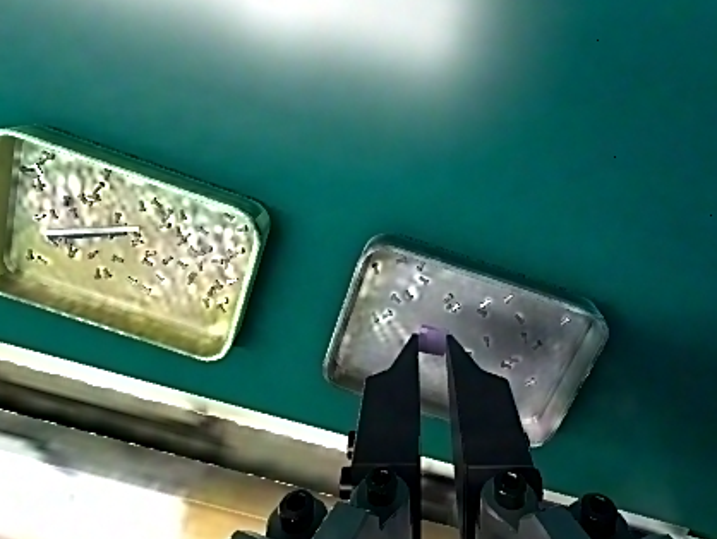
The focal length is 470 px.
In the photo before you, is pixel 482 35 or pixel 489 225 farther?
pixel 489 225

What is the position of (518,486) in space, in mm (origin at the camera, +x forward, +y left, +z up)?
(78, -26, -33)

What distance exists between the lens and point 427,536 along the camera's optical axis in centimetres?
18.5

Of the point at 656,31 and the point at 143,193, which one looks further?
the point at 143,193

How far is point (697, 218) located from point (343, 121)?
0.409 ft

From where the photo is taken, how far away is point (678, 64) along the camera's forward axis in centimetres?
12.2

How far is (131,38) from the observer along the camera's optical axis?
14.7 centimetres

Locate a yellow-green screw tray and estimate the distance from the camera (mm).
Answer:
(172, 263), 180 mm

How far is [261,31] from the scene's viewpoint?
13.9 cm

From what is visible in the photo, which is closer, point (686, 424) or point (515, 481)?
point (515, 481)

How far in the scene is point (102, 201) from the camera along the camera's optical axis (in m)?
0.17

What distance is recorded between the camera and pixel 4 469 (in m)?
0.18

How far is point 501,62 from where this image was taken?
131 millimetres

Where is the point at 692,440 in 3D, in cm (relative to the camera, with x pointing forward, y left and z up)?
(18.8, -13.7, -6.7)

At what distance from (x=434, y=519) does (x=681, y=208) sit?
0.555ft

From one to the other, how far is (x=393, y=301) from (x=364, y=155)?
5.4cm

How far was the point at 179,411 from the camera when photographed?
0.716ft

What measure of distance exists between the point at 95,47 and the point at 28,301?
0.300ft
